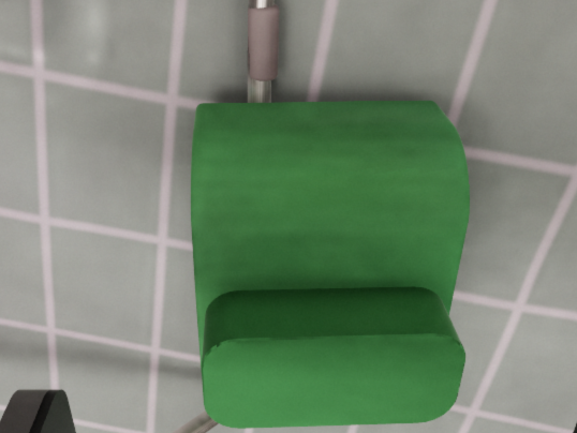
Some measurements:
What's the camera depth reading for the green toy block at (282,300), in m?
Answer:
That's 0.145 metres.
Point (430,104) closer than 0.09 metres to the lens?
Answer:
No
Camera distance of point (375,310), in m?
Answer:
It's about 0.143 metres away.
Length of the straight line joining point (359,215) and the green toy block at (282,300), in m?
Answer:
They're about 0.027 metres apart.
